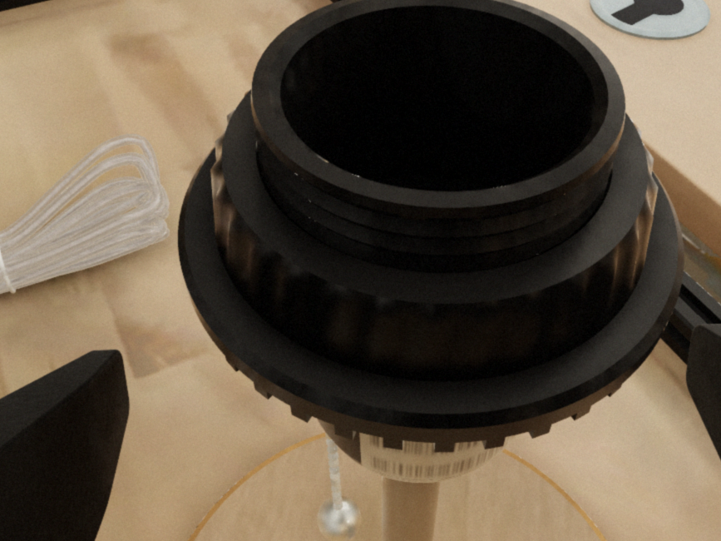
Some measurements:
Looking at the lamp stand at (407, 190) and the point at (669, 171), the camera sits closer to the lamp stand at (407, 190).
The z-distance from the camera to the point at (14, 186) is 385 mm.
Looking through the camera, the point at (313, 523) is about 233 mm away.
